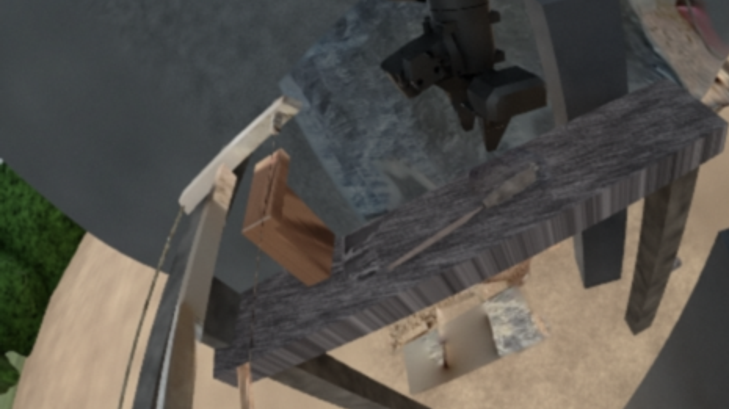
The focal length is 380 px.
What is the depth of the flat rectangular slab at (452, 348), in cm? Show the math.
Actual size ≈ 50.0 cm
Edges: (406, 371), (531, 309)
Apparent size = √((531 − 406)² + (371 − 309)²) = 140 px
Depth = focal length × actual size / apparent size = 380 × 50.0 / 140 = 135.7 cm
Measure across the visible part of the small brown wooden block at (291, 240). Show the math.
Actual size ≈ 19.0 cm
Edges: (254, 175), (316, 282)
Apparent size = √((316 − 254)² + (282 − 175)²) = 124 px
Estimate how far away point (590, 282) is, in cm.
117.9
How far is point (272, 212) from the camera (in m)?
0.454
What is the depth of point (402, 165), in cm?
123.3
